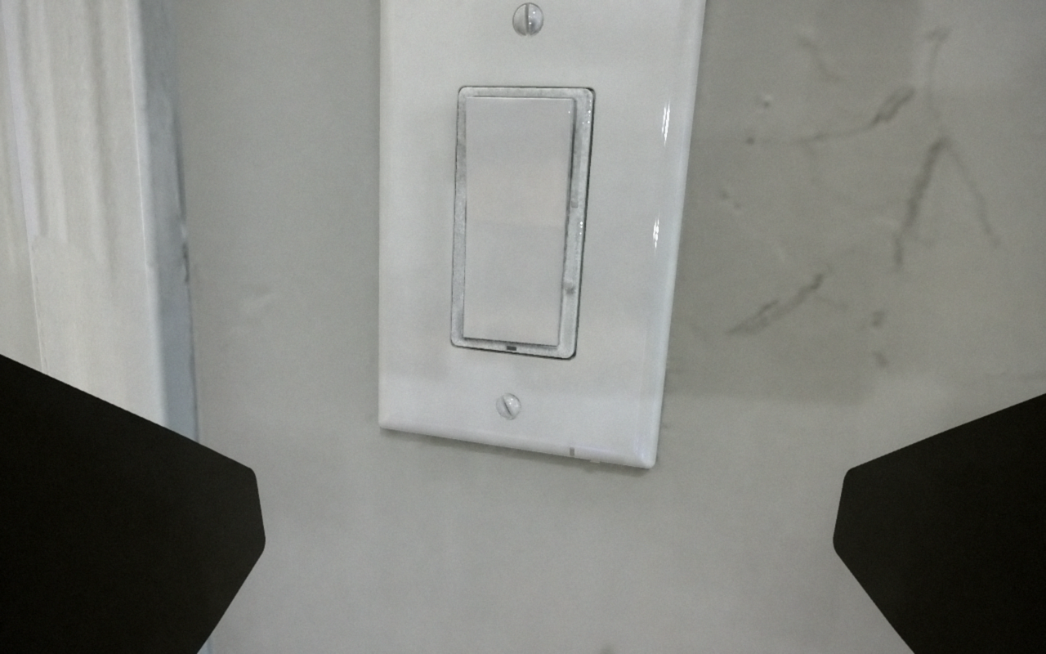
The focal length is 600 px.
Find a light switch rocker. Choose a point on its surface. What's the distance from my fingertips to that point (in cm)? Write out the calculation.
Where the fingertips would meet: at (549, 504), depth ≈ 7.6 cm
Light switch rocker: at (534, 227), depth ≈ 14.8 cm
Ahead = object depth - fingertip depth = 14.8 - 7.6 = 7.2 cm
Right of the fingertips ≈ 0.0 cm
Down from the fingertips ≈ -4.7 cm
Straight-line distance = sqrt(ahead^2 + right^2 + down^2) = sqrt(7.2^2 + 0.0^2 + (-4.7)^2) = 8.6 cm
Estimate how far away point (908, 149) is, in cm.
13.4
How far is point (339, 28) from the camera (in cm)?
16.0
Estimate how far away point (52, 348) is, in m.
0.193
